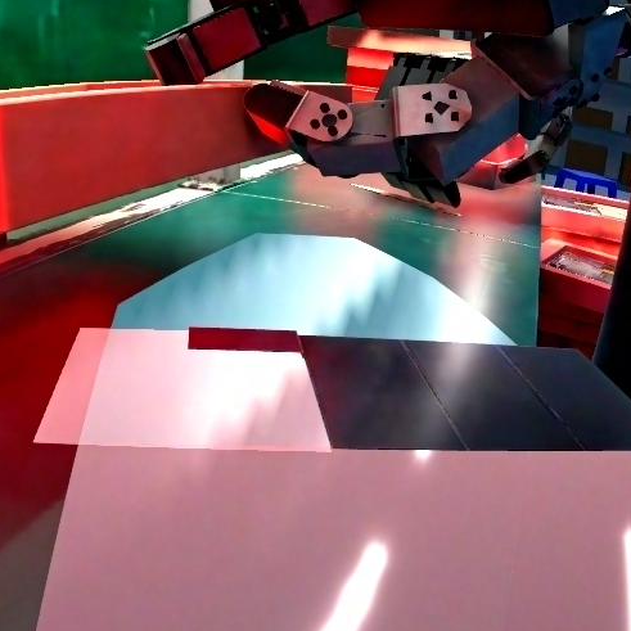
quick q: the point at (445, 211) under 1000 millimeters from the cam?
yes
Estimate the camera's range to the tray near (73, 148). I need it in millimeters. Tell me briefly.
I'd estimate 187 millimeters.
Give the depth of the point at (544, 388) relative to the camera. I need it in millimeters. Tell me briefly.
About 323 millimeters.
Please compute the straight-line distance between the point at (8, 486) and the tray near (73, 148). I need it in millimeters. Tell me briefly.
approx 114 millimeters
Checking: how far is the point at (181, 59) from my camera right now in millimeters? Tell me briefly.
Roughly 292 millimeters from the viewpoint.
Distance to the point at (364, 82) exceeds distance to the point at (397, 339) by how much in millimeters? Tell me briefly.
It's 838 millimeters deeper.
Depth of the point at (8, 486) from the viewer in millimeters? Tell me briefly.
207 millimeters or so.
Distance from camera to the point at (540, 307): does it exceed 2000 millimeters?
no
